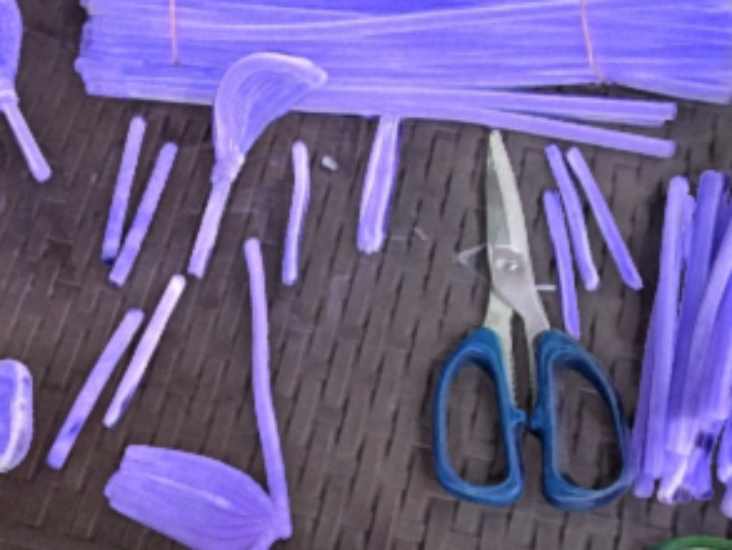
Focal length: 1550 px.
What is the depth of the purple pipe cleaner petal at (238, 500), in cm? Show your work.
Real span ~ 6.7 cm
Opposite edges: (143, 445), (292, 531)
Span in pixels = sqrt((292 - 143)**2 + (531 - 445)**2) = 172 px
Distance = focal length * real span / span in pixels = 1550 * 6.7 / 172 = 60.4 cm
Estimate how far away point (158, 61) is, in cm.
71.7
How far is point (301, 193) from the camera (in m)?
0.675
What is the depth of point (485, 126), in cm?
69.8
